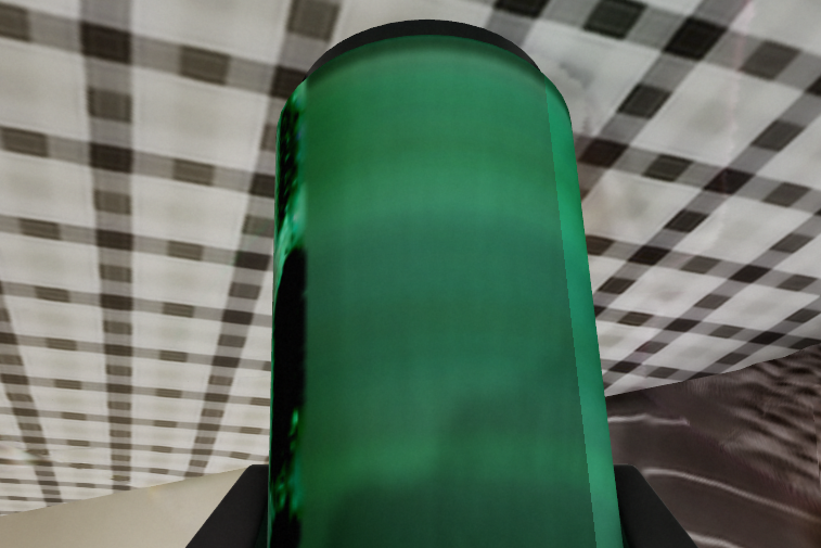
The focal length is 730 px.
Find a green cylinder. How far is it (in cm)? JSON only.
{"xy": [464, 481], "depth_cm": 7.5}
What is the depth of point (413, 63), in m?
0.103
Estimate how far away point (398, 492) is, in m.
0.074
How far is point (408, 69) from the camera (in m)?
0.102
